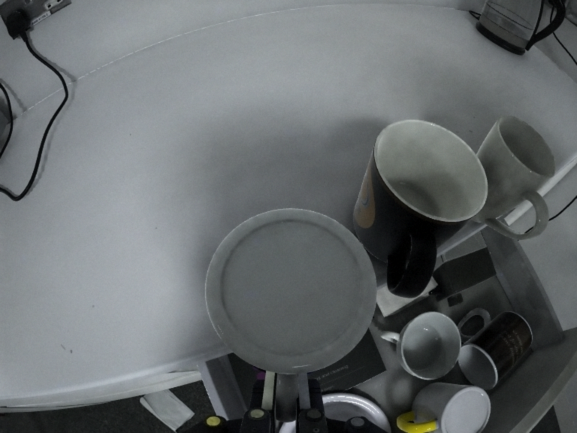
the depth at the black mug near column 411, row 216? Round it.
16 cm
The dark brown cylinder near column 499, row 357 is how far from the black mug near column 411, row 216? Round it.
31 cm
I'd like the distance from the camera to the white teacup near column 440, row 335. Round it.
36 cm
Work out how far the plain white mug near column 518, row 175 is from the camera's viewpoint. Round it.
17 cm
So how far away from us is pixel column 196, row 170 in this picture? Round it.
29 cm
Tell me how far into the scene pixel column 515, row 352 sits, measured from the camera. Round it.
27 cm
